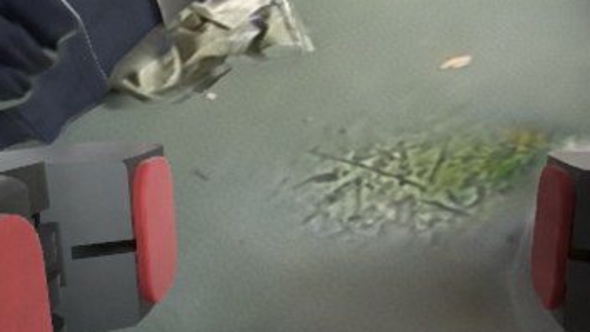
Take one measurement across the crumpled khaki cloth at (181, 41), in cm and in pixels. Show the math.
Real size ≈ 29.8 cm
Opposite edges: (115, 65), (289, 4)
Apparent size = √((289 - 115)² + (65 - 4)²) = 184 px
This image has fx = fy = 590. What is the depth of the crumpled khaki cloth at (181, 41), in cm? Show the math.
Distance = focal length · real size / apparent size = 590 · 29.8 / 184 = 95.6 cm
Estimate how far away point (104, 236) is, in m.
0.127
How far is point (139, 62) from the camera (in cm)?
87.2
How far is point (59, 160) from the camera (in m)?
0.122
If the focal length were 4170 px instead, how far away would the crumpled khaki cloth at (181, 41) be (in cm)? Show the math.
Distance = focal length · real size / apparent size = 4170 · 29.8 / 184 = 675.4 cm
